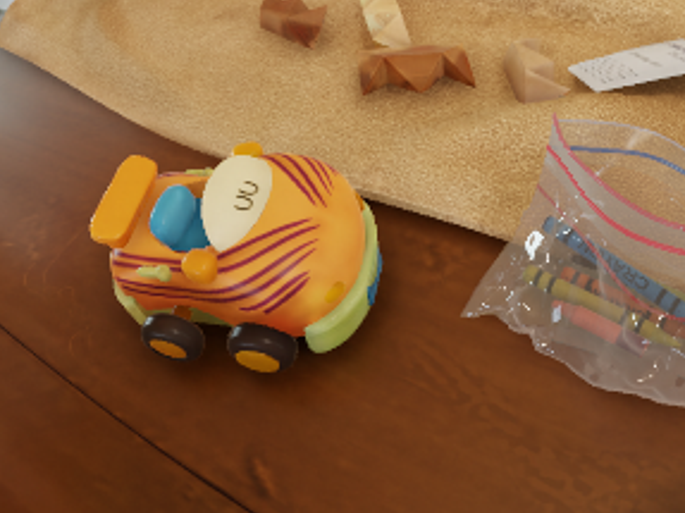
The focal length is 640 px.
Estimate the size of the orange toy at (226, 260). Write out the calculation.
Physical size ~ 11.5 cm
Edges: (112, 275), (376, 242)
Size in pixels = sqrt((376 - 112)**2 + (275 - 242)**2) = 266 px
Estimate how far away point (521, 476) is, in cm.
21.6
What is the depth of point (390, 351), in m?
0.26
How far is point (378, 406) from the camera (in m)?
0.25
